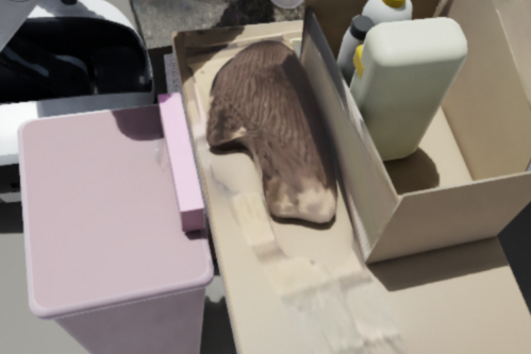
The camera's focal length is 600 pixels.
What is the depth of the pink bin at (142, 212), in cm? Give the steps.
Real size ~ 29.7 cm
Edge pixels: (25, 257), (205, 229)
Size in pixels = sqrt((205 - 25)**2 + (257 - 229)**2) = 182 px
Depth = focal length * real size / size in pixels = 600 * 29.7 / 182 = 97.9 cm
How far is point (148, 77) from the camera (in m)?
1.92
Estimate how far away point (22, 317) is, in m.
1.77
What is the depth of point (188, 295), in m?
1.11
